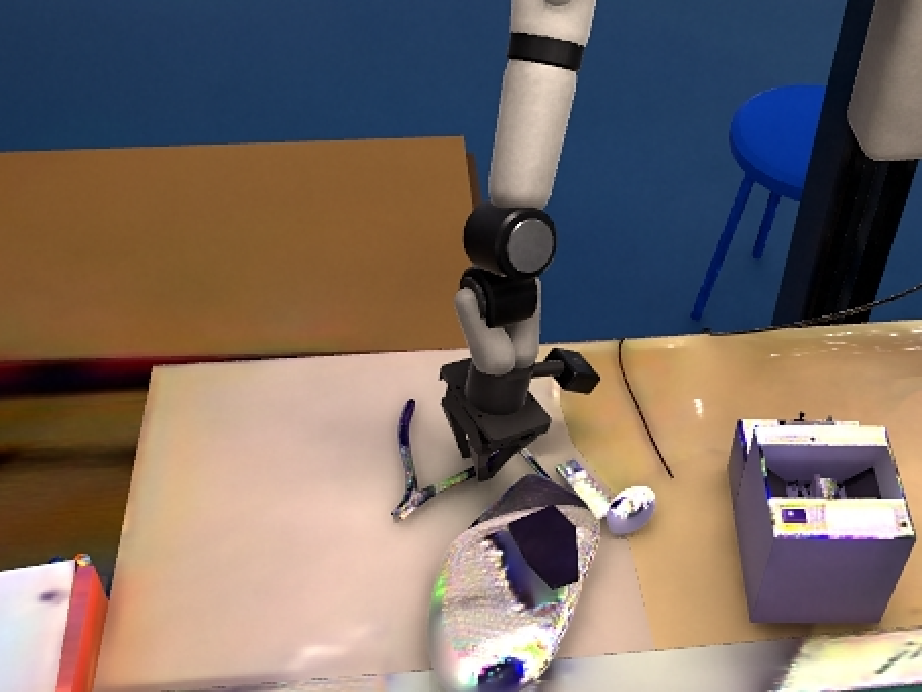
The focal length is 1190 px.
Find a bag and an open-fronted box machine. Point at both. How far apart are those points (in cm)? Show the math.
Bag: pixel (507, 585), depth ≈ 102.4 cm
Open-fronted box machine: pixel (847, 572), depth ≈ 99.9 cm
Gap in the image plane ≈ 28.7 cm
Depth gap = 102.4 - 99.9 = 2.5 cm
Straight-line distance = sqrt(gap in the image plane^2 + depth gap^2) = sqrt(28.7^2 + 2.5^2) = 28.8 cm
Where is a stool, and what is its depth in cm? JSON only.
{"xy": [774, 157], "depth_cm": 204.2}
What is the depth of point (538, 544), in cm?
103.9
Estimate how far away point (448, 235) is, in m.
1.857
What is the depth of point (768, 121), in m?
2.119
